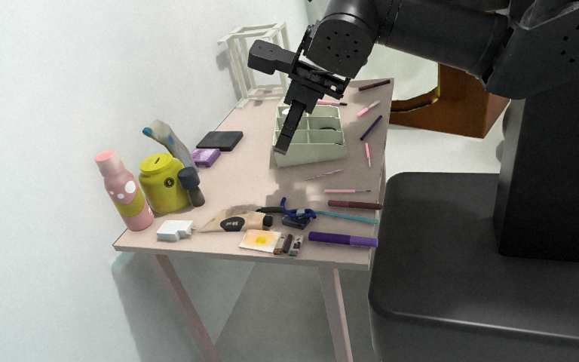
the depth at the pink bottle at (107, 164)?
0.733 metres
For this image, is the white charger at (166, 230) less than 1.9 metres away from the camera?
Yes
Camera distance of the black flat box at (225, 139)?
1.070 metres
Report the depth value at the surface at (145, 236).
0.805 metres
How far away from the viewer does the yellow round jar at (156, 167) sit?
0.809 metres
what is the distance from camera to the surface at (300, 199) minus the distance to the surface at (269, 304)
-0.533 metres
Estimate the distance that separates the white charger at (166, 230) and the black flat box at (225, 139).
0.373 metres
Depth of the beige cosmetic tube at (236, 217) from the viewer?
0.770 metres
